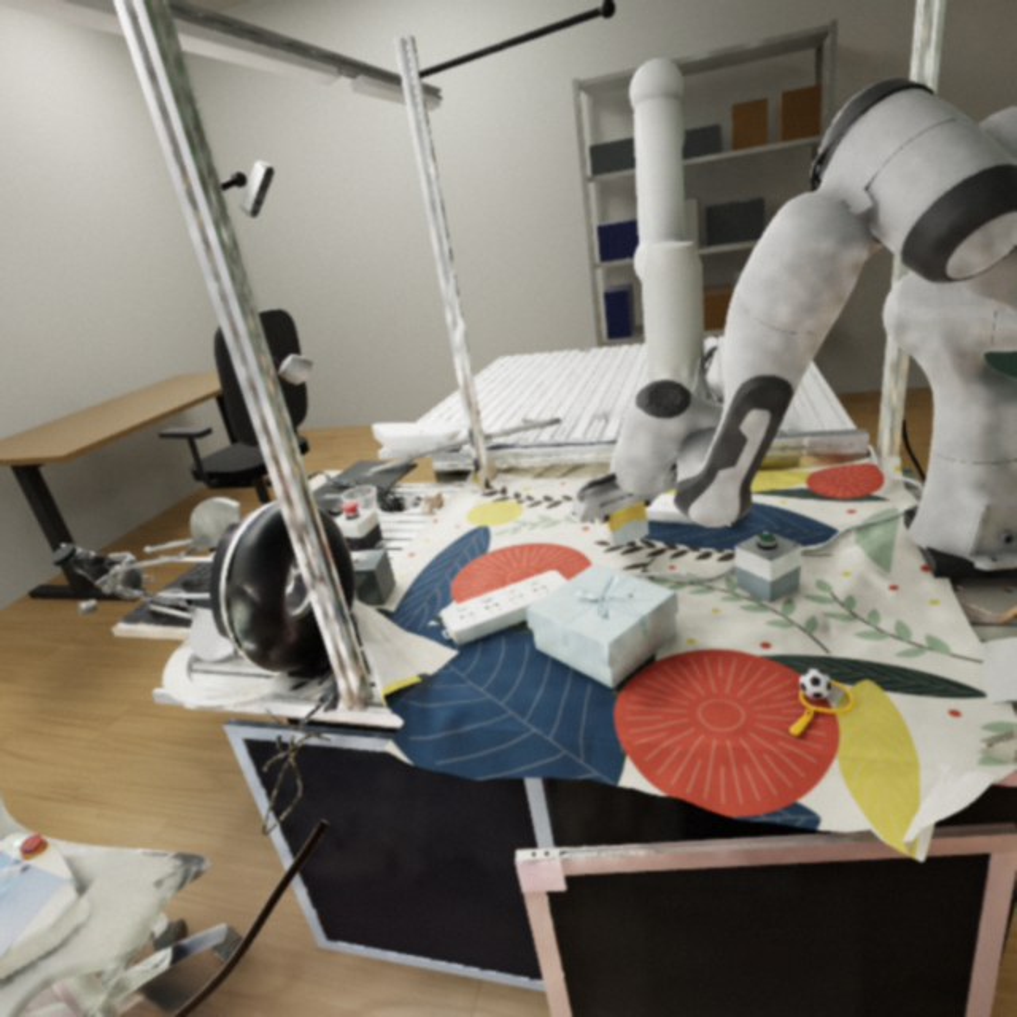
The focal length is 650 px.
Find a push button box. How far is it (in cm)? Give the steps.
Position in the image: (779, 561)
Endpoints: (766, 602), (769, 532)
Size in the image = √((769 − 766)² + (602 − 532)²) = 70 px
Actual size ≈ 10.4 cm
Distance from the camera = focal length × actual size ÷ size in the image = 650 × 10.4 ÷ 70 = 96.6 cm
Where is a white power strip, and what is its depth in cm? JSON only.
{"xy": [496, 607], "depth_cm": 101.2}
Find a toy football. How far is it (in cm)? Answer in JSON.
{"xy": [809, 682], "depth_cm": 76.8}
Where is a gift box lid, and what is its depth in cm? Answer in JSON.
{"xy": [590, 607], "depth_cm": 89.5}
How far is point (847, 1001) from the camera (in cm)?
79.7
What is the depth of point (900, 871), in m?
0.705
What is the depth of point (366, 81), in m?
1.699
